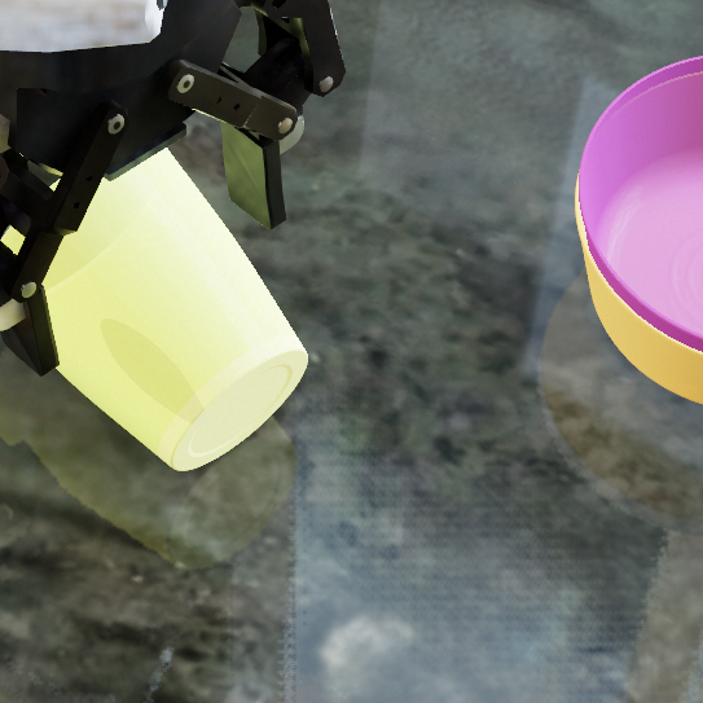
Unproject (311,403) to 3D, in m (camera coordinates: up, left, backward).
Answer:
(-0.017, 0.013, -1.037)

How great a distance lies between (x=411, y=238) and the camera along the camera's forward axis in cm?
107.6

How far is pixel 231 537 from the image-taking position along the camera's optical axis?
1.01 m

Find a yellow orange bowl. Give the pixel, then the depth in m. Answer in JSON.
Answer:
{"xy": [653, 343], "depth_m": 1.014}

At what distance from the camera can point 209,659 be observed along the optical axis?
3.221ft

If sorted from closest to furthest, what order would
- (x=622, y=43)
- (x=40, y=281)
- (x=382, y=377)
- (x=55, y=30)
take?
1. (x=55, y=30)
2. (x=40, y=281)
3. (x=382, y=377)
4. (x=622, y=43)

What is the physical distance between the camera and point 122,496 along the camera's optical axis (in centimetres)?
101.2

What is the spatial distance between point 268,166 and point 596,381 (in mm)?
131

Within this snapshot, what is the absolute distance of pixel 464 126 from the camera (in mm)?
1105

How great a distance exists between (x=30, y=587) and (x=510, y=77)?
26.1 cm

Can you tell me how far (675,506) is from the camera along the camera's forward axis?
3.361ft

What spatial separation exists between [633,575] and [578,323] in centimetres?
9.6

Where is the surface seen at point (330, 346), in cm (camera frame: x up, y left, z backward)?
(0.2, 0.7, -105.0)

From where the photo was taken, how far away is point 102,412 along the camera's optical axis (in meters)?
1.03

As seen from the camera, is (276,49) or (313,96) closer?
(276,49)

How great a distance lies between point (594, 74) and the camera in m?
1.12

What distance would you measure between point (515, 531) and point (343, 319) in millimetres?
96

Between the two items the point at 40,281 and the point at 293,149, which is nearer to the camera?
the point at 40,281
